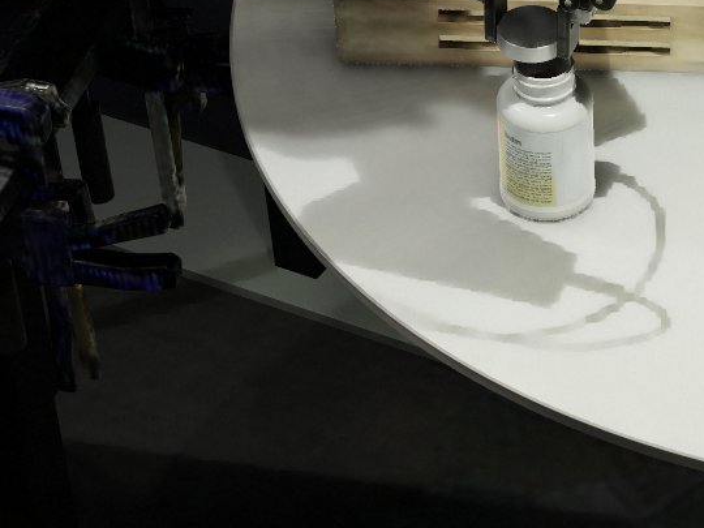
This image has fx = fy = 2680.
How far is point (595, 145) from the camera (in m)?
1.650
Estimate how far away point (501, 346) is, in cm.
150.7
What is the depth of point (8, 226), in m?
1.877
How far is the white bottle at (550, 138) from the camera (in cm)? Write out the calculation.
Real size ≈ 5.5 cm
Endpoints: (499, 141), (593, 136)
Apparent size = √((593 - 499)² + (141 - 136)²) = 94 px
Distance = focal length × real size / apparent size = 2680 × 5.5 / 94 = 156.8 cm
